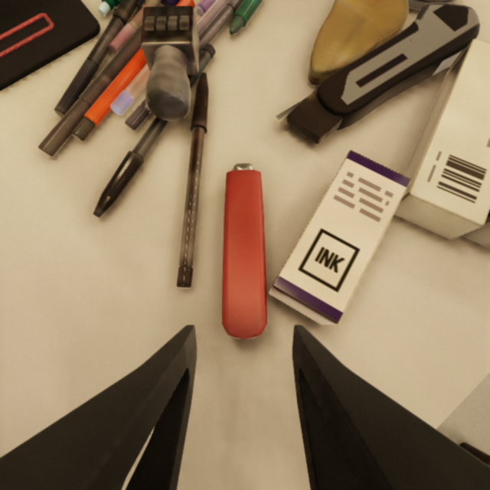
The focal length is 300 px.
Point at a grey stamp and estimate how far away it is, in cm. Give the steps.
Pixel: (169, 100)
Endpoints: (169, 6), (169, 120)
Size in pixels = 120 - 6 = 114 px
Physical size ≈ 7.1 cm
Depth = focal length × physical size / size in pixels = 300 × 7.1 / 114 = 18.7 cm
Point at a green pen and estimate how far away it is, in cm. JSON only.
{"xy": [243, 14], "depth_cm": 21.3}
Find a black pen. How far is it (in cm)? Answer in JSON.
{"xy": [201, 94], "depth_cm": 19.8}
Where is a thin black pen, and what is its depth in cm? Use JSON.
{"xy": [83, 79], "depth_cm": 20.5}
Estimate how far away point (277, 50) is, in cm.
21.7
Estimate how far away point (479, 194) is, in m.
0.157
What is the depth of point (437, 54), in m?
0.189
